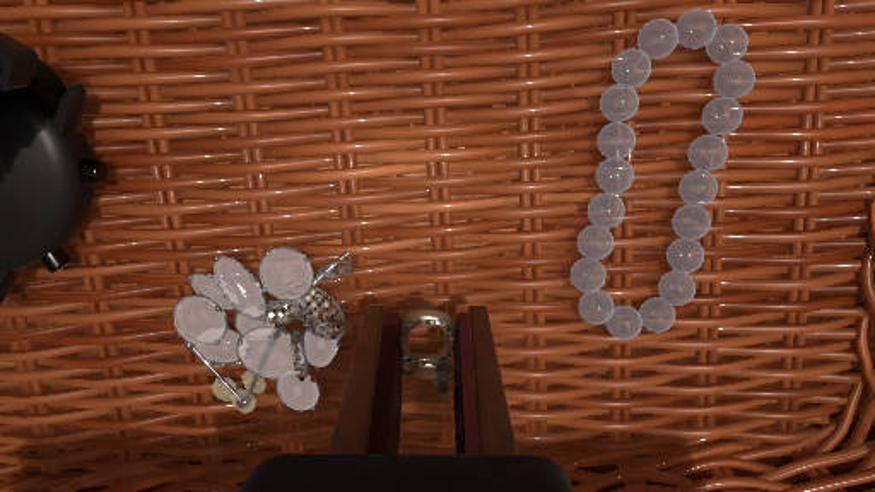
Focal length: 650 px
What's the depth of the flower-shaped brooch in this frame? (Unit: centimeters)
14.7
What's the depth of the translucent bead bracelet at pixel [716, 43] in this frame? (Unit: centimeters)
13.0
State whether the translucent bead bracelet appears left or right of the gripper.
right
In the gripper's own coordinates, how far up or down is the translucent bead bracelet from its approach axis? (Unit: centimeters) Use signs: + is up.
5.6
